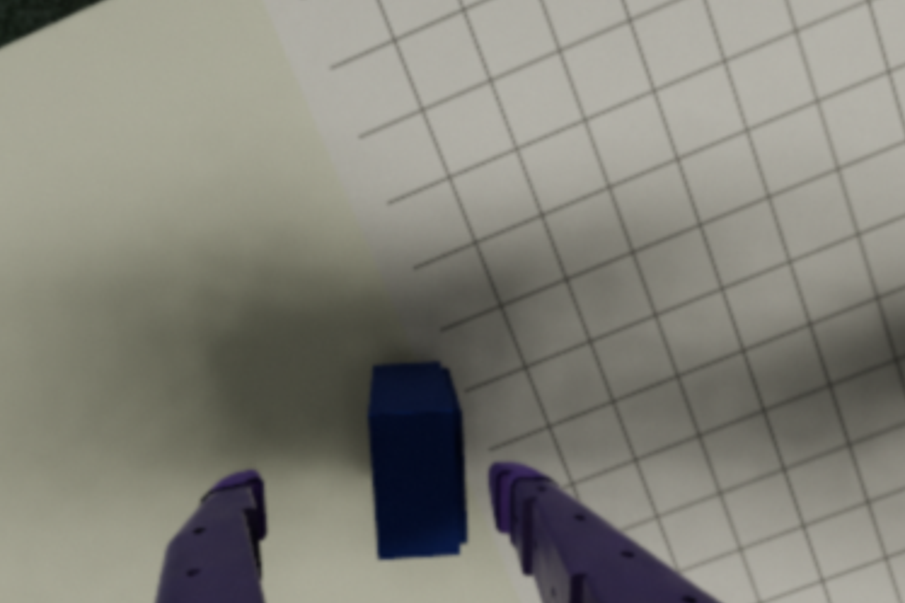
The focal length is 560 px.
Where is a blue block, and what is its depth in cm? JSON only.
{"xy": [431, 420], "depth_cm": 11.0}
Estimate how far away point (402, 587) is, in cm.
15.1
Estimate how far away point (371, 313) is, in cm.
14.1
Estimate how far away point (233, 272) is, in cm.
14.0
